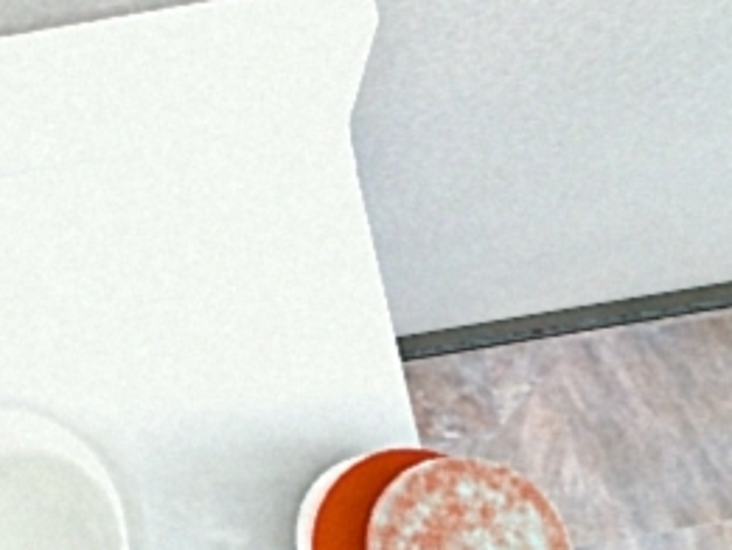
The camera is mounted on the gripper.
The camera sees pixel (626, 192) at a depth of 58.9 centimetres.
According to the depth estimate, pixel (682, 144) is 51.5 centimetres from the camera.
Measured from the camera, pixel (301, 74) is 25.5 centimetres away.
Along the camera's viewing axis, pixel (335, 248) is 28.7 centimetres out.
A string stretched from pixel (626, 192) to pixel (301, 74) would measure 39.4 centimetres.
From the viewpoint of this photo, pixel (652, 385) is 122.3 centimetres away.
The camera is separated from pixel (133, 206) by 27.5 centimetres.
